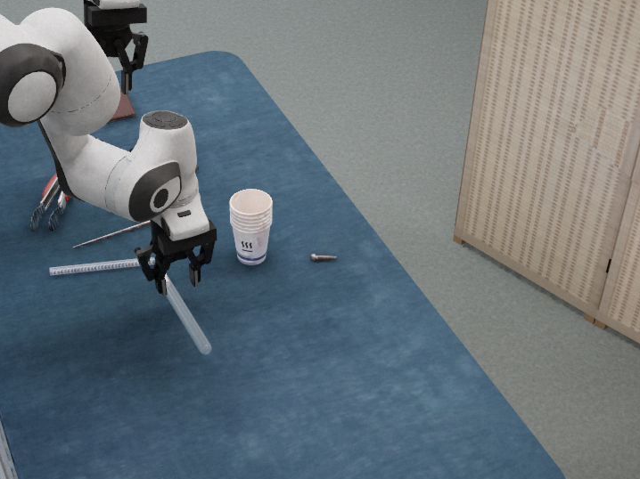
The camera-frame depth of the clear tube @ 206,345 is 1.90 m.
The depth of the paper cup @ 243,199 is 2.07 m.
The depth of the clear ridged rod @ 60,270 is 2.05 m.
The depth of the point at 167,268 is 1.93 m.
